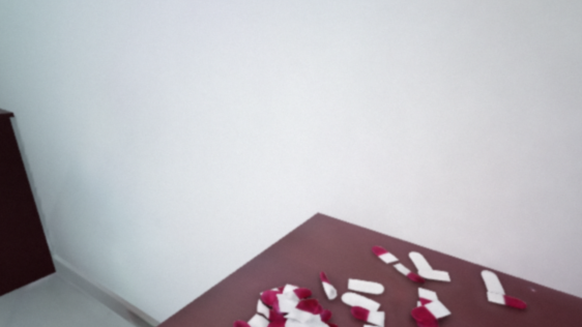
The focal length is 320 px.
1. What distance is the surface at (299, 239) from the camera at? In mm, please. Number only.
548
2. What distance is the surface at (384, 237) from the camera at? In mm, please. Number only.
557
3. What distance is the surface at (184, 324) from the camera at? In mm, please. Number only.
372
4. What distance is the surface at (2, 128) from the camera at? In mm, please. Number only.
1384
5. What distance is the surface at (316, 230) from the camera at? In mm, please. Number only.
579
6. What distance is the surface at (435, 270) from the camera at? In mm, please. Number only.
455
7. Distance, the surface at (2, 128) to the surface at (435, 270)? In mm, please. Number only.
1637
